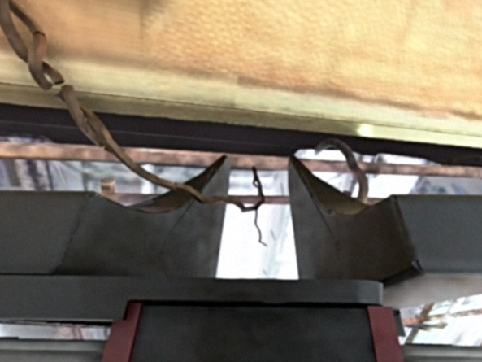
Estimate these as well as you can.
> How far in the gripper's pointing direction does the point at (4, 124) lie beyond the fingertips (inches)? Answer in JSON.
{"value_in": 3}
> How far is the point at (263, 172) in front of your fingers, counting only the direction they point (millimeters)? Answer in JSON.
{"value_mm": 12}
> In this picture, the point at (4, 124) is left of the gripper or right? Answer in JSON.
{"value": "left"}
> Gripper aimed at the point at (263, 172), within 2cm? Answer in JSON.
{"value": false}
